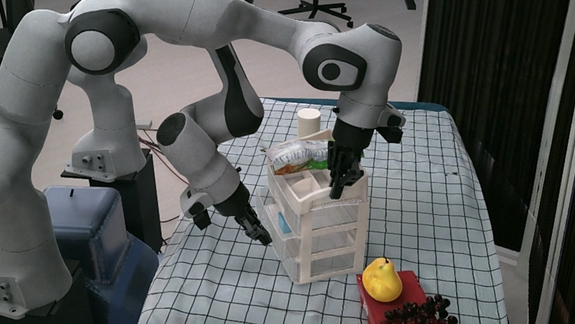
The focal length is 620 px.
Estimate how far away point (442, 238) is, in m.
1.460
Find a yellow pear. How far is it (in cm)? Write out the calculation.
Location: (390, 285)
Opposite edges: (372, 262), (390, 300)
Size in the image = √((390 - 372)² + (300 - 262)²) = 42 px
Actual size ≈ 8.1 cm
Depth = focal length × actual size / size in the image = 620 × 8.1 / 42 = 119.6 cm
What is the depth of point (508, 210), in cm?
228.3
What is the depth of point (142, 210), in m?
1.770
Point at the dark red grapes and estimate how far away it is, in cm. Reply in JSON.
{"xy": [407, 318], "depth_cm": 115.6}
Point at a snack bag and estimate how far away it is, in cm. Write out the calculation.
Location: (301, 151)
Opposite edges: (296, 140), (300, 171)
Size in the image = √((300 - 296)² + (171 - 140)²) = 31 px
Actual size ≈ 6.5 cm
Depth = focal length × actual size / size in the image = 620 × 6.5 / 31 = 130.0 cm
